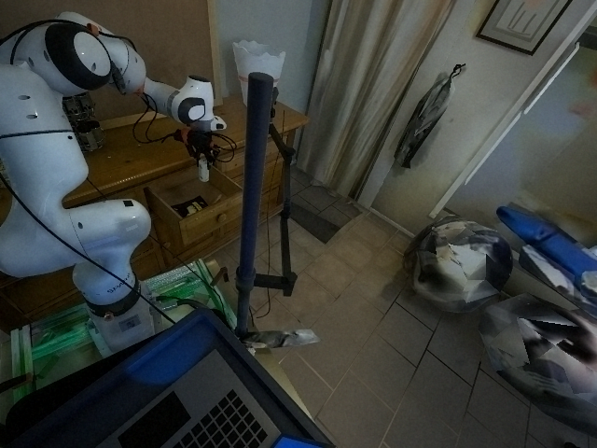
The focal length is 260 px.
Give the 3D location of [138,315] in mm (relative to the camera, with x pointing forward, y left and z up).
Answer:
(688, 417, -237)

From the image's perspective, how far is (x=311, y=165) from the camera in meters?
2.740

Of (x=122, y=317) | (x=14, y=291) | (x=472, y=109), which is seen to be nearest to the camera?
(x=122, y=317)

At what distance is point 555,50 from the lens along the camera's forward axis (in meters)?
1.393

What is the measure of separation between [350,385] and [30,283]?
1554mm

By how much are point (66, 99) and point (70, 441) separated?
1.038 m

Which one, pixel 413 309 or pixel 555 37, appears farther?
pixel 413 309

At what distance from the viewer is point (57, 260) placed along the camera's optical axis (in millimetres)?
489

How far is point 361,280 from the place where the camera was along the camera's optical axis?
198.8cm

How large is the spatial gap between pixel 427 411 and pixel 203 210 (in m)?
1.601

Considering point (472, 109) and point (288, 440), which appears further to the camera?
point (472, 109)

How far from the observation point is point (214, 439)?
471 millimetres

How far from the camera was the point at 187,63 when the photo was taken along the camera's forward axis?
1.356 meters

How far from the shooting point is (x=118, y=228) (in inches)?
20.90

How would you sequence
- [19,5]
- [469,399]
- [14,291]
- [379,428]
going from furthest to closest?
[469,399]
[379,428]
[14,291]
[19,5]

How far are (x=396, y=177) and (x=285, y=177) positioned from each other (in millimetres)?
1714

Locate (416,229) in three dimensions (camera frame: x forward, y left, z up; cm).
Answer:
(237.6, -106.2, -4.6)

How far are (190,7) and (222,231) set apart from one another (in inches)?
47.47

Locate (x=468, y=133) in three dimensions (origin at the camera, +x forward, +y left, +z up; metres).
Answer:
(1.799, -1.160, 0.620)

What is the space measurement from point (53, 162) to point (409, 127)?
1.957 meters

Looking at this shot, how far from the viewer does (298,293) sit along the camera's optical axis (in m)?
1.810

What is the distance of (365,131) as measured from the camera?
219.6cm

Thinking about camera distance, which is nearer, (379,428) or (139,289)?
(139,289)
